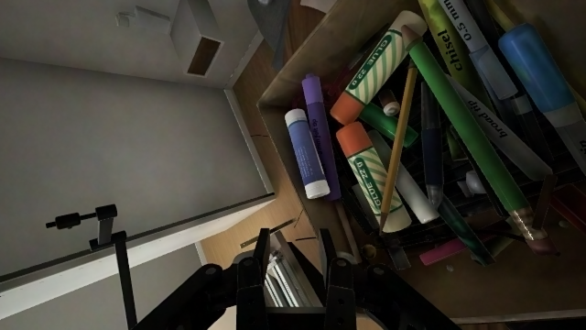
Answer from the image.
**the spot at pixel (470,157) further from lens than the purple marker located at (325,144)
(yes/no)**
No.

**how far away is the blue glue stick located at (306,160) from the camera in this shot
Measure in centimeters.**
The depth is 20cm.

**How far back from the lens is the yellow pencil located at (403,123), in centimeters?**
Approximately 18cm.

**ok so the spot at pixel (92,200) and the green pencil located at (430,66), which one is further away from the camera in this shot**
The spot at pixel (92,200), by depth.

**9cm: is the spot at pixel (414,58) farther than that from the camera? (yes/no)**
Yes.

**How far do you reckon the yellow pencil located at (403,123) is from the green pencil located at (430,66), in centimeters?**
About 4cm.

